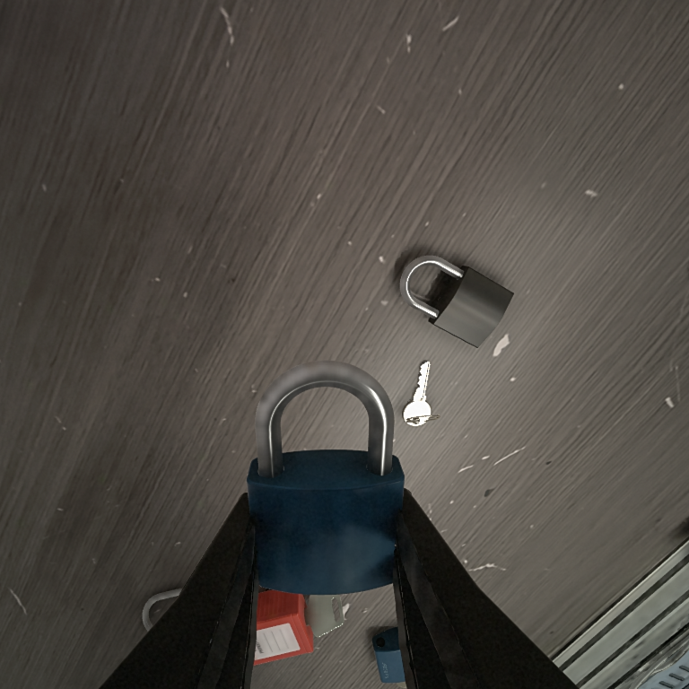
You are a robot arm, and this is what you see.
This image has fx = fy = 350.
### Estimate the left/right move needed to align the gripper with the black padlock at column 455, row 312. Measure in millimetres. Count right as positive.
65

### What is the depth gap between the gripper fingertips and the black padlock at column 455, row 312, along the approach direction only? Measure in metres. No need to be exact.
0.09

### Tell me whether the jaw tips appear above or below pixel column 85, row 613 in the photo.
above

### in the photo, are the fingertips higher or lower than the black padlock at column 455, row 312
lower

